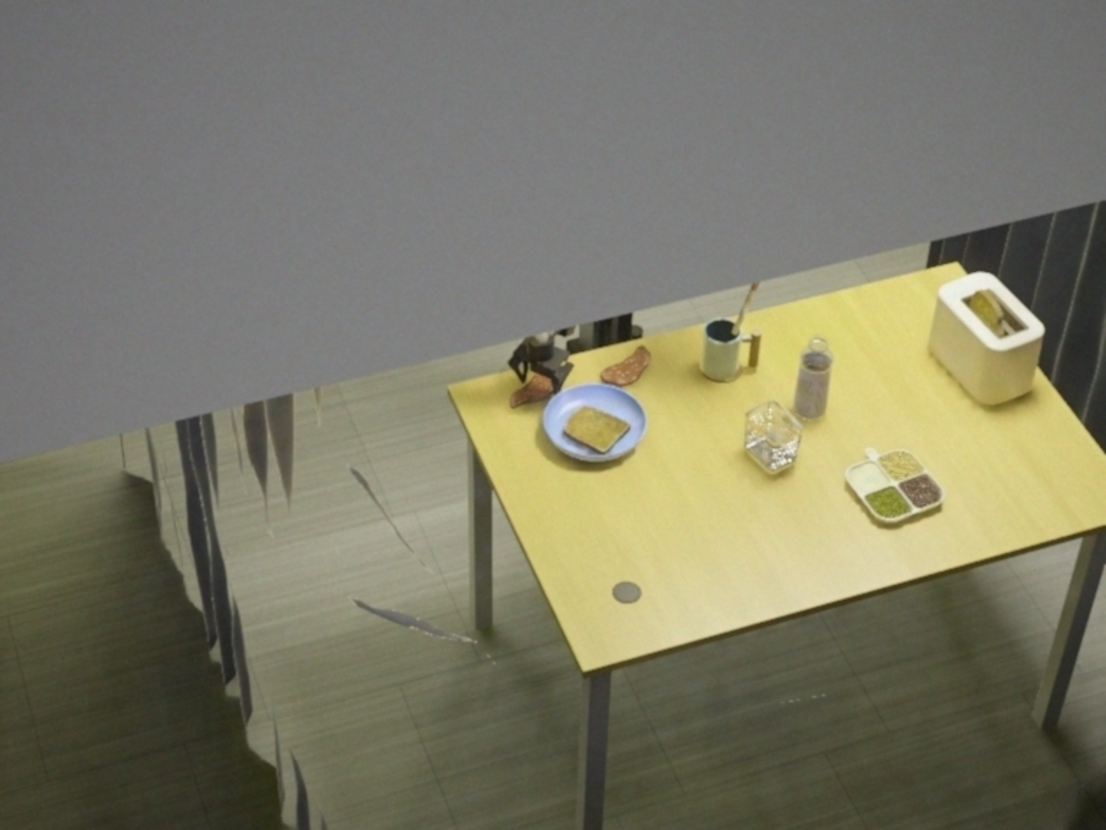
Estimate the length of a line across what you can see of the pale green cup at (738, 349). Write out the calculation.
Physical size: about 12.5 cm
Edge pixels: (701, 347), (760, 351)
Size in the image = sqrt((760 - 701)^2 + (351 - 347)^2) = 59 px
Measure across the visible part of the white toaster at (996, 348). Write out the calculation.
Physical size: about 27.3 cm
Edge pixels: (939, 291), (1032, 385)
Size in the image = sqrt((1032 - 939)^2 + (385 - 291)^2) = 132 px
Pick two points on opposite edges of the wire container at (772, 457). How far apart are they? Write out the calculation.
Physical size: about 13.9 cm
Edge pixels: (747, 411), (796, 460)
Size in the image = sqrt((796 - 747)^2 + (460 - 411)^2) = 69 px
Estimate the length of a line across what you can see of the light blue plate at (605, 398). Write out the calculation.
Physical size: about 21.0 cm
Edge pixels: (543, 422), (646, 422)
Size in the image = 646 - 543 = 103 px
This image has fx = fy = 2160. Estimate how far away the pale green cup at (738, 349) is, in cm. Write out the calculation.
Depth = focal length * physical size / size in the image = 2160 * 12.5 / 59 = 457.6 cm
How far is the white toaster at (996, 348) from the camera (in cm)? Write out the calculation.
Depth = focal length * physical size / size in the image = 2160 * 27.3 / 132 = 446.7 cm
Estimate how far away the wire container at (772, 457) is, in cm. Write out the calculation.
Depth = focal length * physical size / size in the image = 2160 * 13.9 / 69 = 435.1 cm
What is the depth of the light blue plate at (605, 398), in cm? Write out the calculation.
Depth = focal length * physical size / size in the image = 2160 * 21.0 / 103 = 440.4 cm
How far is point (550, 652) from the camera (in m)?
4.918
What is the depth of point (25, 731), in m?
4.736
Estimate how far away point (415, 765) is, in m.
4.688
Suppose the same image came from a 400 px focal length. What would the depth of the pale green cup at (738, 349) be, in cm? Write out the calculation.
Depth = focal length * physical size / size in the image = 400 * 12.5 / 59 = 84.7 cm
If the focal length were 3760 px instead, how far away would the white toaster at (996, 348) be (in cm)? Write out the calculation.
Depth = focal length * physical size / size in the image = 3760 * 27.3 / 132 = 777.6 cm
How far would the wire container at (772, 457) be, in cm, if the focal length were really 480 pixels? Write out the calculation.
Depth = focal length * physical size / size in the image = 480 * 13.9 / 69 = 96.7 cm
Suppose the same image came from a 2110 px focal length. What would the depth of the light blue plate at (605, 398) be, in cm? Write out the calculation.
Depth = focal length * physical size / size in the image = 2110 * 21.0 / 103 = 430.2 cm
